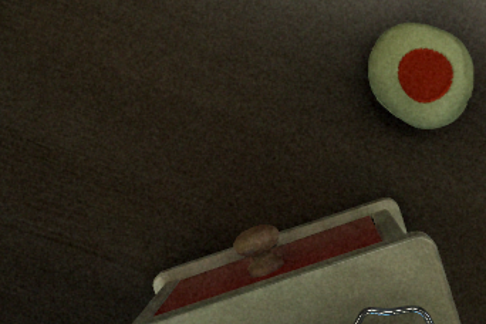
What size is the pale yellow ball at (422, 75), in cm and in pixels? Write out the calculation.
Real size ~ 5.5 cm
Endpoints: (372, 50), (468, 98)
Size in pixels = sqrt((468 - 372)**2 + (98 - 50)**2) = 107 px
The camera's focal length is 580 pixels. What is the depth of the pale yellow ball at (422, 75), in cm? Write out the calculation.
Depth = focal length * real size / size in pixels = 580 * 5.5 / 107 = 29.8 cm
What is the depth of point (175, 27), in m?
0.315
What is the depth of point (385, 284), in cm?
22.8
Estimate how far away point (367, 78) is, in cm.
32.0
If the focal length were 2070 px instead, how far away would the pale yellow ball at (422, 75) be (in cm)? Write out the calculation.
Depth = focal length * real size / size in pixels = 2070 * 5.5 / 107 = 106.4 cm
